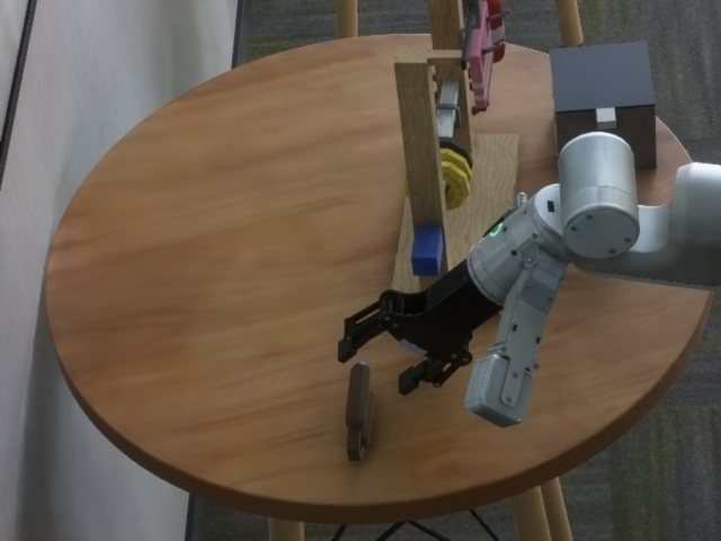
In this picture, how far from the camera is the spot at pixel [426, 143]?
2.04 metres.
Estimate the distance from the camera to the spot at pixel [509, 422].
1.89 metres.
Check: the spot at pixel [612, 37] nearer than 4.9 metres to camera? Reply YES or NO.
YES.
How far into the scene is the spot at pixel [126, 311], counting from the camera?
2.22 metres.
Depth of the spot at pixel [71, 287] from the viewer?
2.25 metres.
